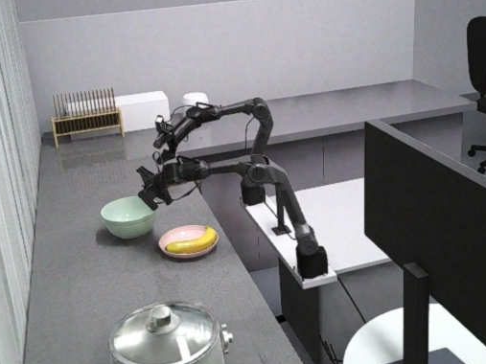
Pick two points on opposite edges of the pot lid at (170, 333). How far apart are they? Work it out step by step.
Real span ≈ 23.0 cm
Opposite edges: (111, 333), (217, 333)
Span in pixels = 217 − 111 = 106 px
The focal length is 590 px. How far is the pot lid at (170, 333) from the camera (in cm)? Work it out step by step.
Depth = focal length × real span / span in pixels = 590 × 23.0 / 106 = 128.0 cm
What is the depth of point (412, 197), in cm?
128.8
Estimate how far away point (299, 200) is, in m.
2.373
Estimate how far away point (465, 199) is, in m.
1.105
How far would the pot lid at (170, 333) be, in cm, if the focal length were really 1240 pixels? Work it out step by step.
Depth = focal length × real span / span in pixels = 1240 × 23.0 / 106 = 269.1 cm
